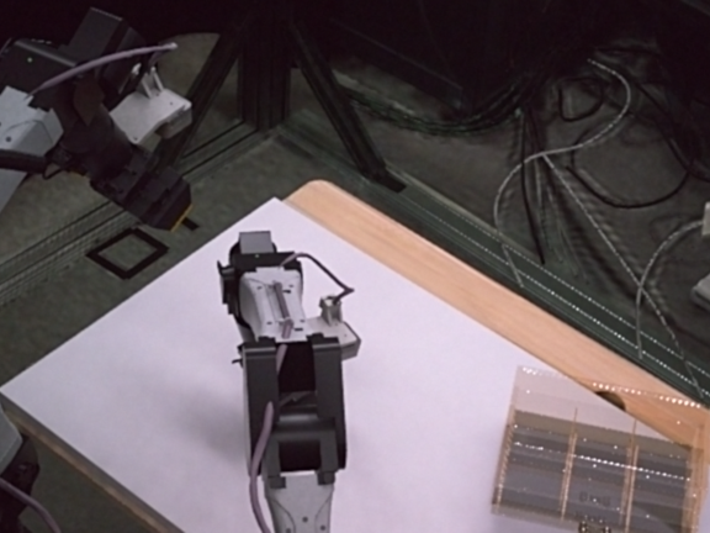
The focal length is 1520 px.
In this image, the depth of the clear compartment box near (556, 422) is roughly 5.6 feet.
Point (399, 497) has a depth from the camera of 5.7 feet.
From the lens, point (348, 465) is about 5.8 feet away.
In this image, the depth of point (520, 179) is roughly 10.5 feet.
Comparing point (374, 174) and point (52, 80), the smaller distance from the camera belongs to point (52, 80).
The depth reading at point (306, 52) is 10.1 feet.
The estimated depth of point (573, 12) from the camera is 11.0 feet.
